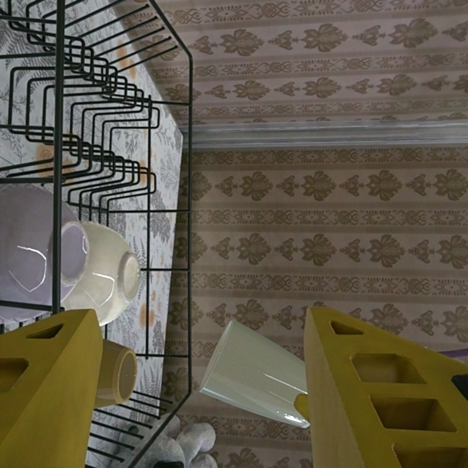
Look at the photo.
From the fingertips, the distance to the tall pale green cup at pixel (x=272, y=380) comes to 37.2 cm.
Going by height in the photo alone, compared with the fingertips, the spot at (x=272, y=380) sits lower.
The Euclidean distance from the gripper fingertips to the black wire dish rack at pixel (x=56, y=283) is 21.4 cm.
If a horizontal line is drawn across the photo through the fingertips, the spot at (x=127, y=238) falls above it.
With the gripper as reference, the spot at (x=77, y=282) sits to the left.
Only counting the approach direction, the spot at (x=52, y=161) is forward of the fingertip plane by 23.4 cm.
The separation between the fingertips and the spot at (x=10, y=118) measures 34.8 cm.
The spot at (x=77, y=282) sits 37.4 cm from the camera.
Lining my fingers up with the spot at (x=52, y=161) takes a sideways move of 12.8 cm to the left.
